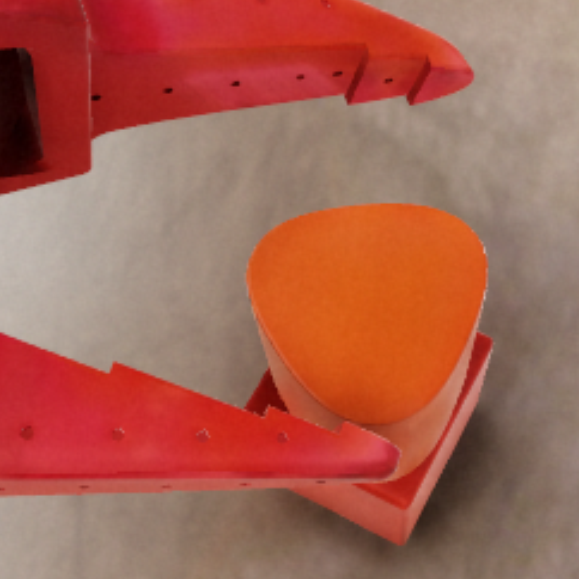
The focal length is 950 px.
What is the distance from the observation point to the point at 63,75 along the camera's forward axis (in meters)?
0.132

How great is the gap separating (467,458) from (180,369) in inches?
2.70

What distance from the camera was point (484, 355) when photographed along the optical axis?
0.176 metres

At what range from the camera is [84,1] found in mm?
134

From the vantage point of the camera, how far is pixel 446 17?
0.851ft

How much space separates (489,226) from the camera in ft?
0.760

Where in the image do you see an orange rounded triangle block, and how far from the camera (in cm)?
(326,302), 14.5 cm

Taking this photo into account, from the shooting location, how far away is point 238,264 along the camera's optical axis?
23.3 cm

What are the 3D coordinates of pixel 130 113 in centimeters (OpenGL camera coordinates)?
(-2.3, 2.6, -14.8)

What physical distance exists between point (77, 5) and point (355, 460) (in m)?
0.066

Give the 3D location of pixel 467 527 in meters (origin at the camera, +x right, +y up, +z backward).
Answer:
(0.039, -0.052, -0.200)

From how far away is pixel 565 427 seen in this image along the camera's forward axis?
20.8 centimetres

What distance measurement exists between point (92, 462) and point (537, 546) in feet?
0.385

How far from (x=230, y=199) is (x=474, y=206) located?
60 millimetres

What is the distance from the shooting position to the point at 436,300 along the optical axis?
0.143 meters
